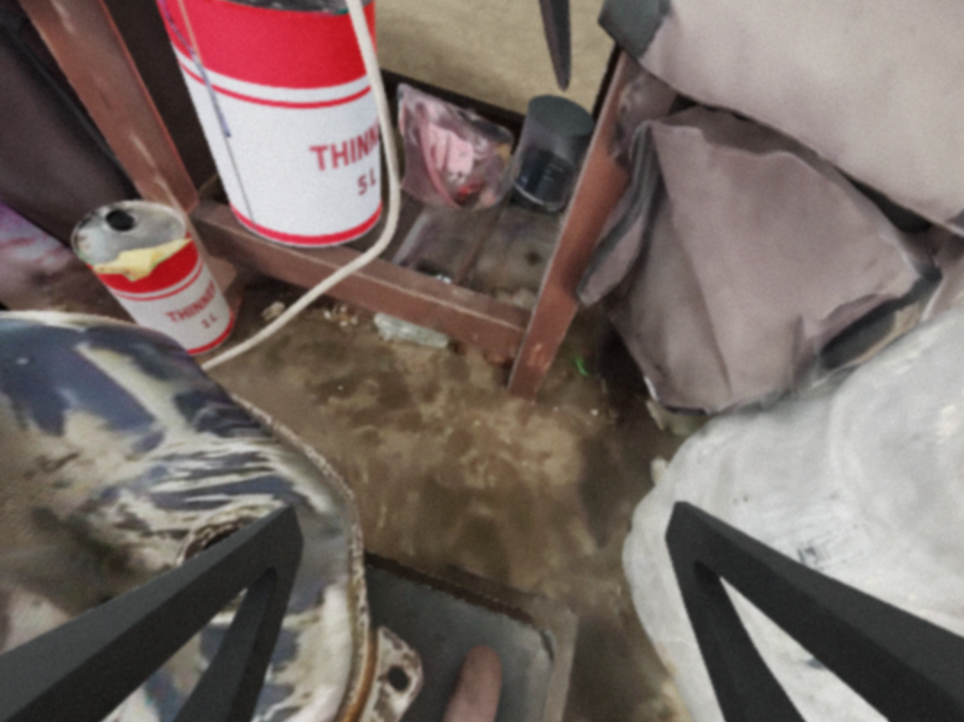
Query: Measure how far the white power cord at (360,15) is from the gripper's fingertips.
[A] 269 millimeters [B] 467 millimeters [C] 90 millimeters [D] 155 millimeters
Result: A
Query: Is the spot at (68,589) beyond where the jaws end up after a 50 millimeters advance along their pointing direction?
[A] Yes [B] No
Result: A
Query: Across and up/down, how far is the spot at (68,589) from where the TCP is pointing?
[A] right by 214 millimeters, down by 103 millimeters [B] left by 214 millimeters, up by 103 millimeters [C] left by 214 millimeters, down by 103 millimeters [D] right by 214 millimeters, up by 103 millimeters
Result: C
Query: Advance the TCP 400 millimeters along its approach direction: would it remain short of the spot at (806,475)?
[A] Yes [B] No
Result: B
Query: If the gripper were to line up with the spot at (806,475), would it shift left or right?
[A] right [B] left
Result: A
